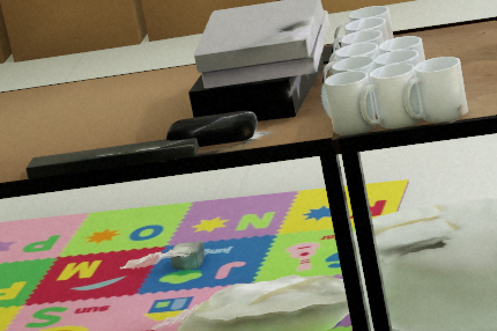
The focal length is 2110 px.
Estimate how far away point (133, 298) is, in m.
5.178
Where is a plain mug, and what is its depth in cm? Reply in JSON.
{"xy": [345, 87], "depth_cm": 381.1}
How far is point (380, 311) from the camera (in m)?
3.957
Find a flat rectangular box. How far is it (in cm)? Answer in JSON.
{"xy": [251, 46], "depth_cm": 396.9}
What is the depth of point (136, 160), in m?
3.929
